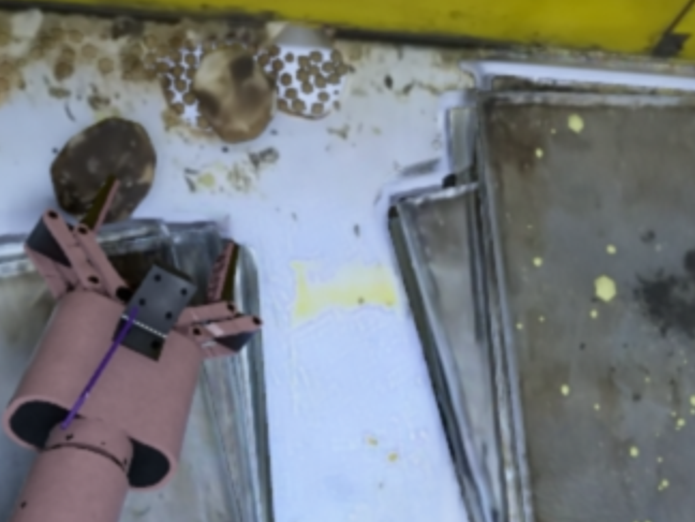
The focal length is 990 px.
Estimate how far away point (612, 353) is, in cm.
80.5
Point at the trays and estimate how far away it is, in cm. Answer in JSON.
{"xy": [421, 323], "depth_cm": 79.8}
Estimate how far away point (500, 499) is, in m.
0.783
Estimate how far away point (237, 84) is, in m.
0.828
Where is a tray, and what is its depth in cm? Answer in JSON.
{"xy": [670, 344], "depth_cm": 82.2}
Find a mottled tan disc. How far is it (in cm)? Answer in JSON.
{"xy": [228, 82], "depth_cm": 82.5}
